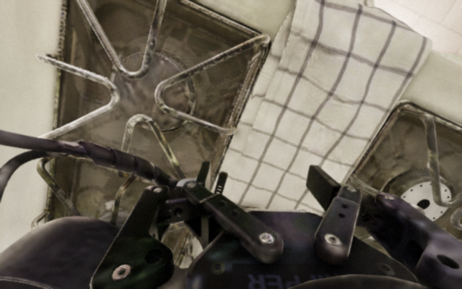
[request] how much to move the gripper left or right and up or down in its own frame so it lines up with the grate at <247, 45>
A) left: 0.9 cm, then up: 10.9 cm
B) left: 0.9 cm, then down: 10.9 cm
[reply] A)
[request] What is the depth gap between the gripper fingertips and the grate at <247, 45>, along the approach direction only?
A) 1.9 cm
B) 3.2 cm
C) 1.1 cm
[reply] B)
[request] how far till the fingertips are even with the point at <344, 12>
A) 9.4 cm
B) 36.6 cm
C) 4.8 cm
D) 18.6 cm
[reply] C)
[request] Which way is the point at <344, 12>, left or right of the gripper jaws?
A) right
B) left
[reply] A)
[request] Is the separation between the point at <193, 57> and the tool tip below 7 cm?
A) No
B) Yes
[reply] A)
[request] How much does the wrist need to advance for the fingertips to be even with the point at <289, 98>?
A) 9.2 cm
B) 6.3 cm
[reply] B)
